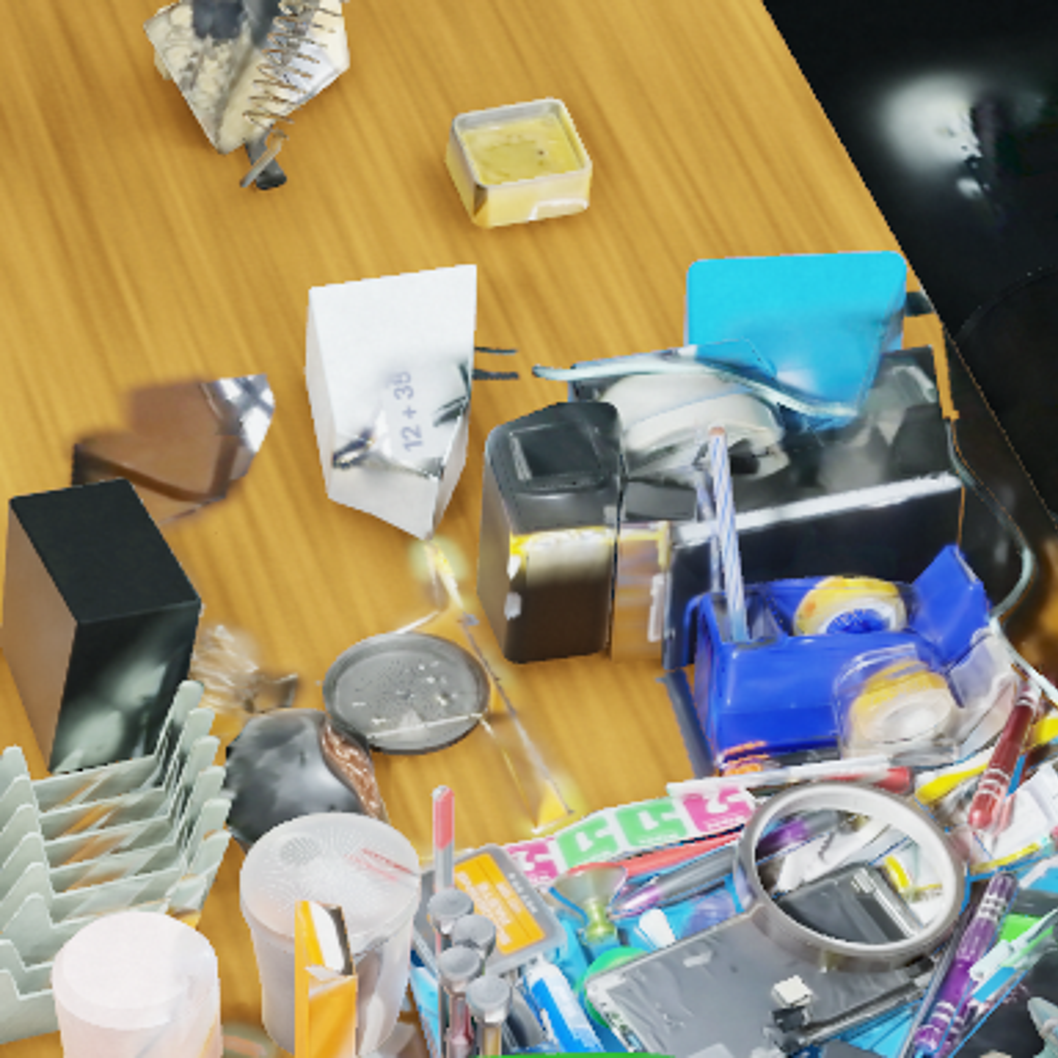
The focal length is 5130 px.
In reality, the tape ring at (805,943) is nine centimetres wide.
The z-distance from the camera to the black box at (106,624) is one hundred ninety-eight centimetres.
